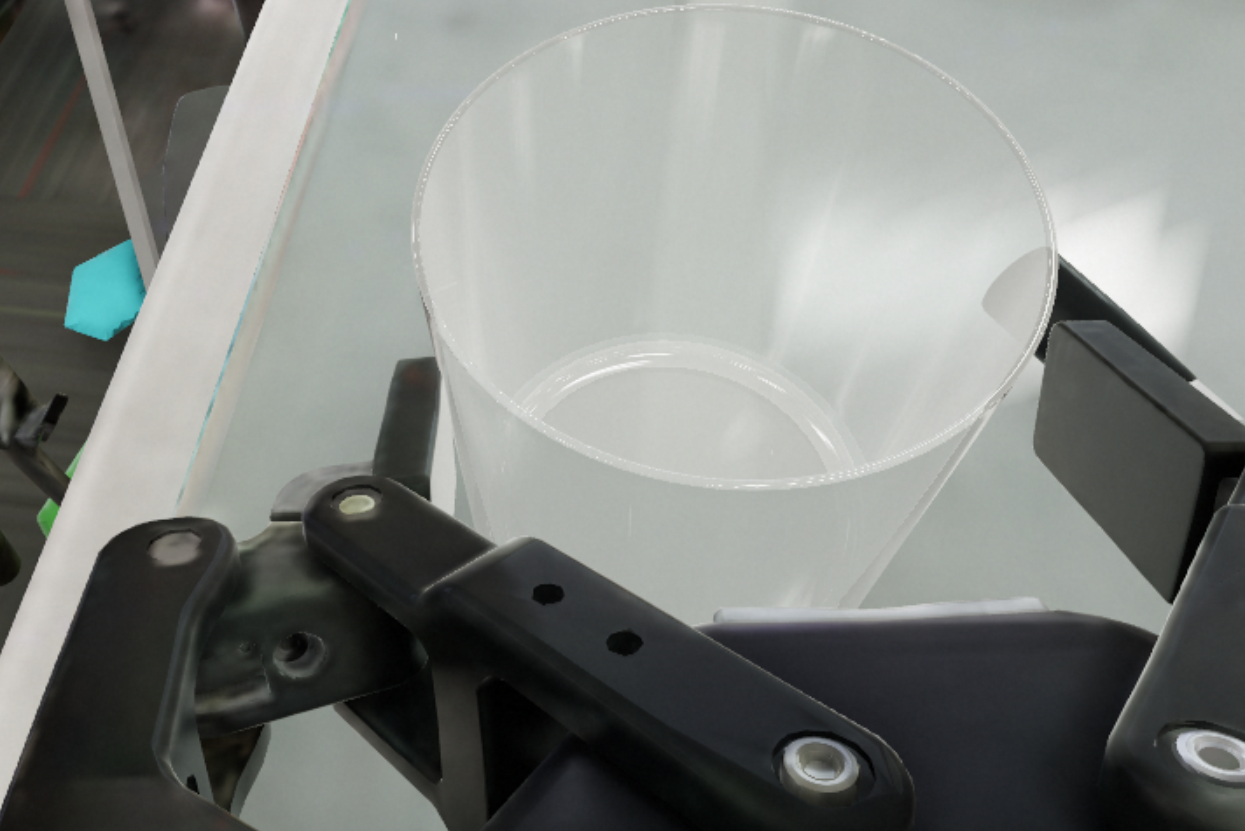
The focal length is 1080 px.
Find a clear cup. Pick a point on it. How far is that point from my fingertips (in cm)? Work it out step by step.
Where the fingertips would meet: at (724, 360), depth: about 17.0 cm
Clear cup: at (658, 252), depth: about 20.6 cm
Ahead = object depth - fingertip depth = 20.6 - 17.0 = 3.6 cm
Right of the fingertips: about -0.4 cm
Down from the fingertips: about -2.0 cm
Total distance = sqrt(ahead^2 + right^2 + down^2) = sqrt(3.6^2 + (-0.4)^2 + (-2.0)^2) = 4.1 cm
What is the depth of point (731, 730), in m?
0.076
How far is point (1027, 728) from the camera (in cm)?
8.3
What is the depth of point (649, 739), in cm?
7.7
